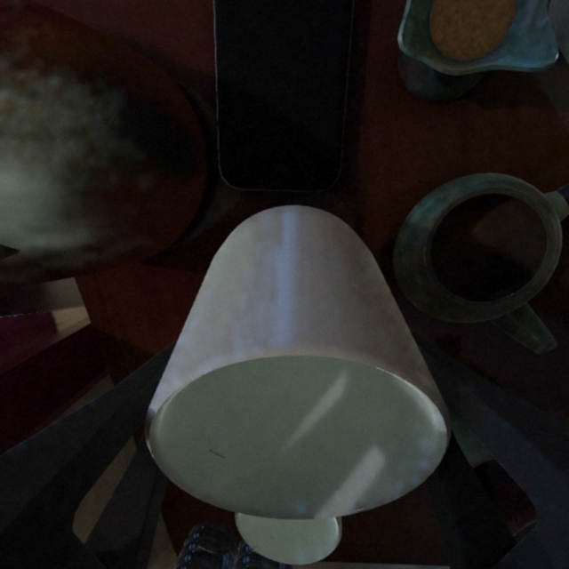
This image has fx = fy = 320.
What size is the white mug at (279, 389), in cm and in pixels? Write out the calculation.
True size ≈ 9.2 cm
Opposite edges: (214, 256), (340, 515)
Apparent size = sqrt((340 - 214)^2 + (515 - 256)^2) = 288 px
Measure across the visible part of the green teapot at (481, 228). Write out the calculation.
True size ≈ 9.1 cm
Opposite edges: (473, 322), (486, 173)
Apparent size = sqrt((486 - 473)^2 + (322 - 173)^2) = 150 px
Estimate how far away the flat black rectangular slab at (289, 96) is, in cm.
21.2
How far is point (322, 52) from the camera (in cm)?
20.1
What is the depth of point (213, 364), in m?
0.065
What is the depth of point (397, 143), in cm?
22.8
